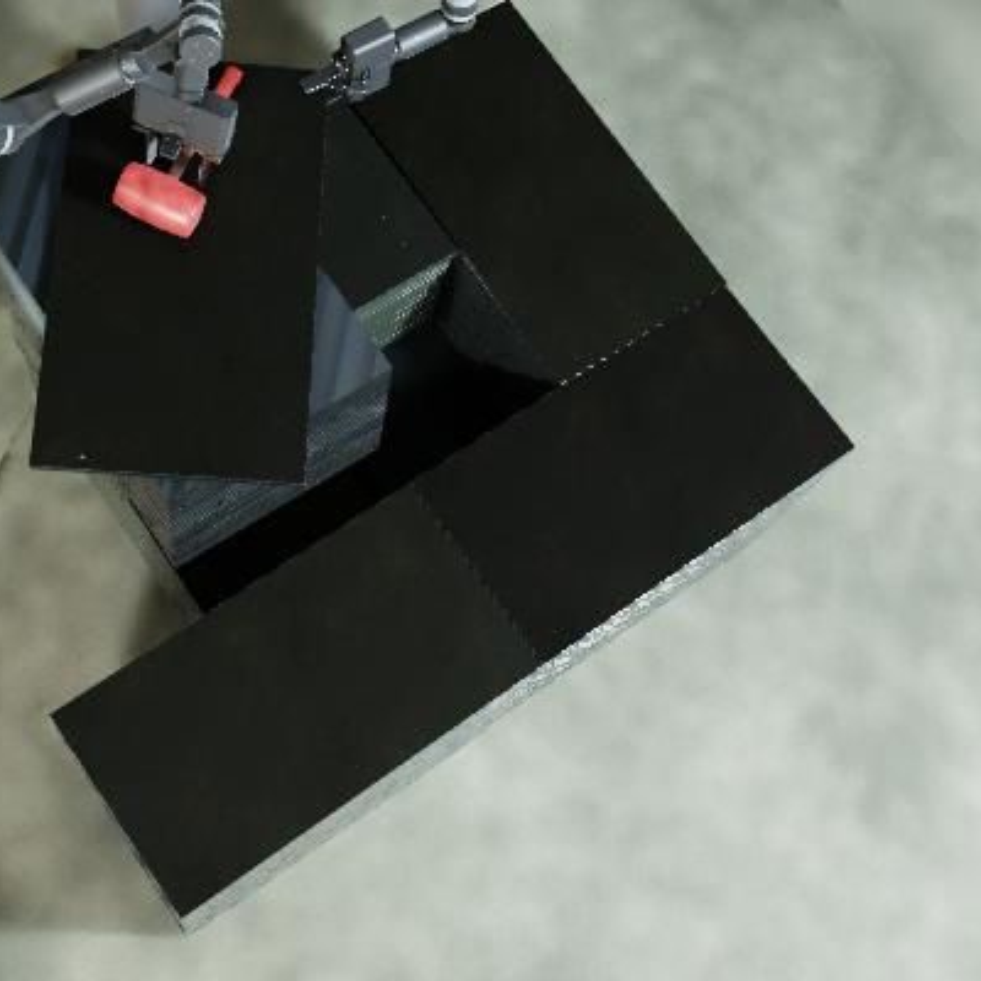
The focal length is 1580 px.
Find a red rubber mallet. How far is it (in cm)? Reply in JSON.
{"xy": [160, 190], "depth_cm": 231.4}
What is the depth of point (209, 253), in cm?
237.5
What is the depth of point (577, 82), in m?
3.63
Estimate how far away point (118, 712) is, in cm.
246.4
